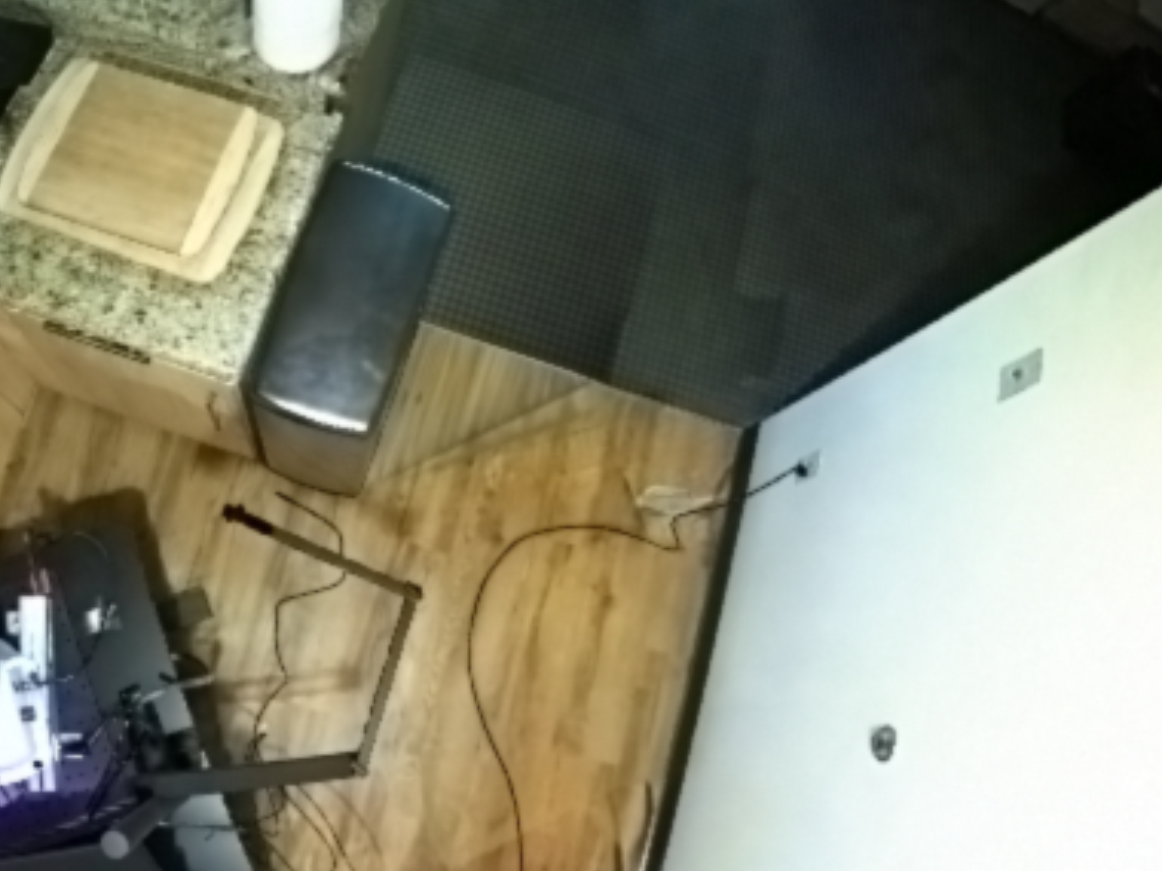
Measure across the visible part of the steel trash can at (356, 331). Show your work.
Physical size ≈ 25.6 cm
Opposite edges: (275, 305), (409, 349)
Size in pixels = sqrt((409 - 275)^2 + (349 - 305)^2) = 141 px
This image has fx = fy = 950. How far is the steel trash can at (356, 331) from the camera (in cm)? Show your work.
Depth = focal length * physical size / size in pixels = 950 * 25.6 / 141 = 172.5 cm
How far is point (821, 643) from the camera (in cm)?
176.0
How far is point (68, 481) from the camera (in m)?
1.955
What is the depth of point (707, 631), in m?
2.310
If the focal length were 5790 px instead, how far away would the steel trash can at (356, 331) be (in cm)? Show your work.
Depth = focal length * physical size / size in pixels = 5790 * 25.6 / 141 = 1051.2 cm
